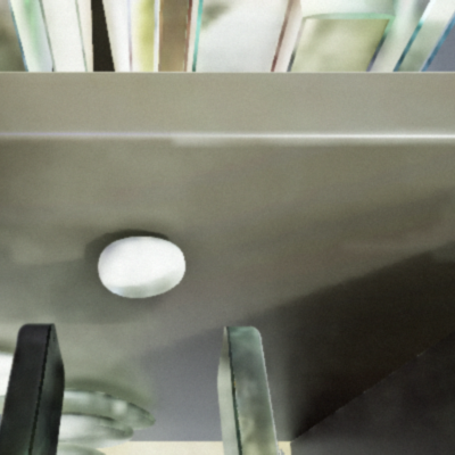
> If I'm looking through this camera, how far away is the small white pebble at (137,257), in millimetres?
Seen from the camera, the small white pebble at (137,257) lies at a depth of 135 millimeters.
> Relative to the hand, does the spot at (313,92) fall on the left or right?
In this image, the spot at (313,92) sits on the gripper's right.
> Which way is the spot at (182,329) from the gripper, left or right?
With the gripper as reference, the spot at (182,329) sits to the right.
